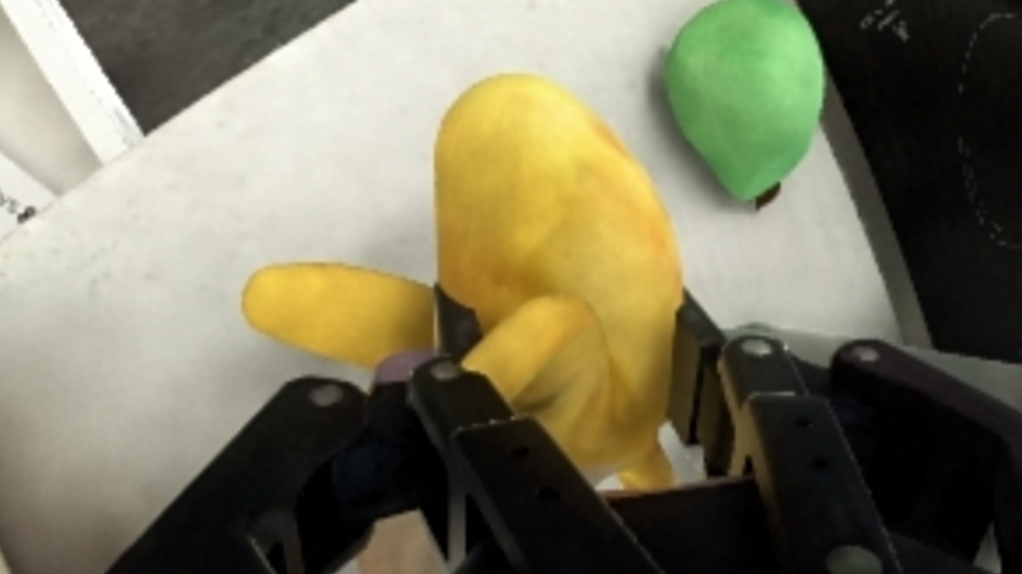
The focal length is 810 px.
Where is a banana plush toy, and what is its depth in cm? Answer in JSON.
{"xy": [533, 253], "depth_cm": 14.2}
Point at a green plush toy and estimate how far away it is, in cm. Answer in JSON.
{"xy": [743, 103], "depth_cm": 26.7}
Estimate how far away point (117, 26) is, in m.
1.069
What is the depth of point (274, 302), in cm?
16.7
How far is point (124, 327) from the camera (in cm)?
25.8
